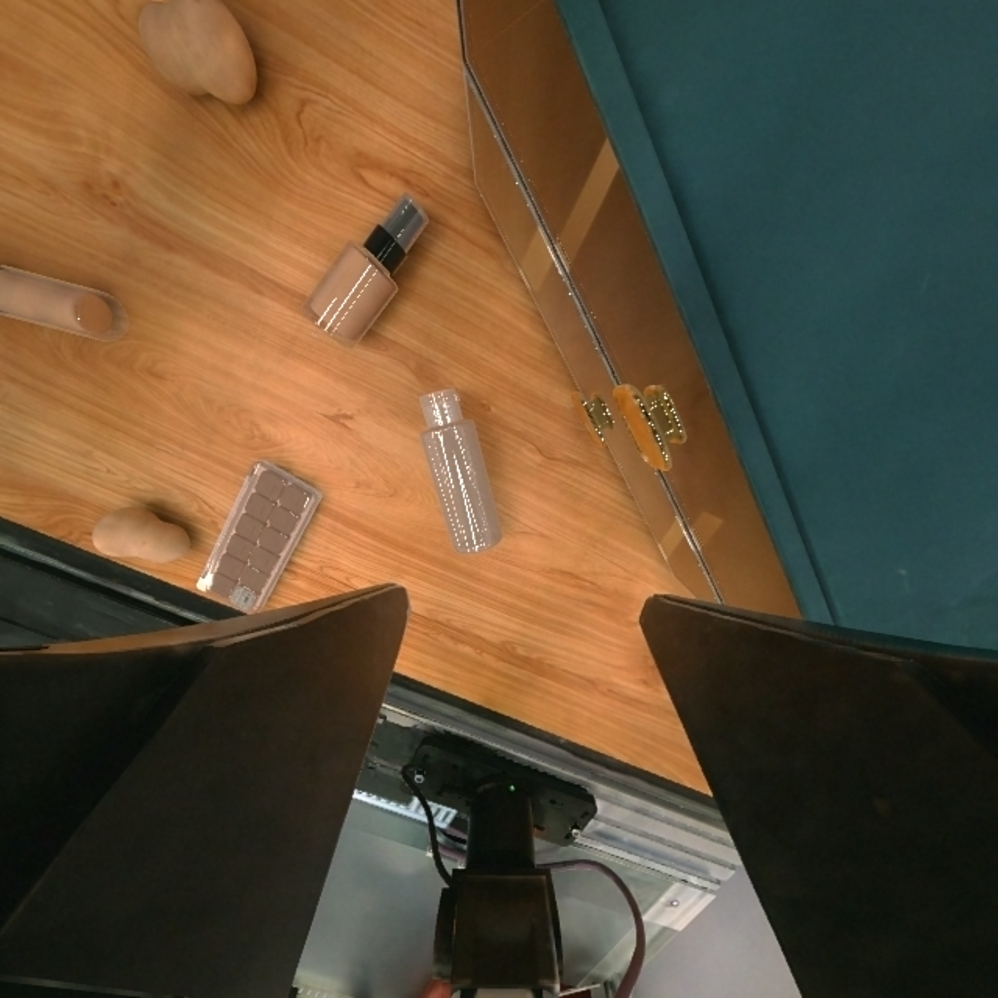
The range from the camera to the beige foundation bottle at (345, 297) is 20.8 centimetres.
The forward offset of the clear bottle at (452, 445) from the gripper's fingertips along the tool axis is 14.0 centimetres.
I need to move sideways to line up with the clear bottle at (452, 445), and the move is 3.7 centimetres to the left.
For alignment with the beige concealer tube at (25, 298), the direction of travel is left.
The photo places the beige concealer tube at (25, 298) at a depth of 21.2 centimetres.
Counting only the direction the gripper points, the brown eyeshadow palette at (256, 540) is ahead of the jaw tips by 14.3 centimetres.
With the gripper as reference, the brown eyeshadow palette at (256, 540) sits to the left.
Straight-line range from the fingertips to the spot at (782, 532): 8.9 centimetres.
